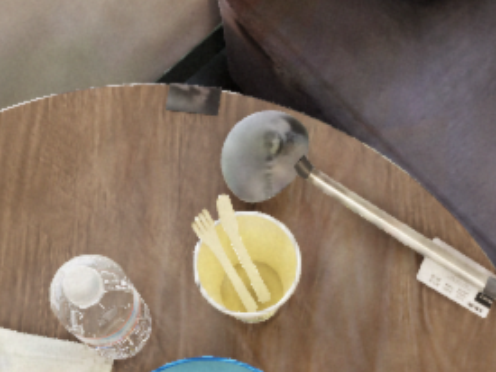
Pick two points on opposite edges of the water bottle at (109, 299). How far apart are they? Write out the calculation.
Physical size ≈ 6.3 cm
Endpoints: (74, 335), (129, 280)
Size in pixels = √((129 − 74)² + (335 − 280)²) = 78 px
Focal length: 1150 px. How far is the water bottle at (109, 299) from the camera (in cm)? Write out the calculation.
Depth = focal length × physical size ÷ size in pixels = 1150 × 6.3 ÷ 78 = 92.9 cm
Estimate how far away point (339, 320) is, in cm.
104.2
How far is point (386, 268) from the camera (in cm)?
104.9
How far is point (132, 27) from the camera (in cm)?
183.5
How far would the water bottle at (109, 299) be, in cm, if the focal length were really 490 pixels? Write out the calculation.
Depth = focal length × physical size ÷ size in pixels = 490 × 6.3 ÷ 78 = 39.6 cm
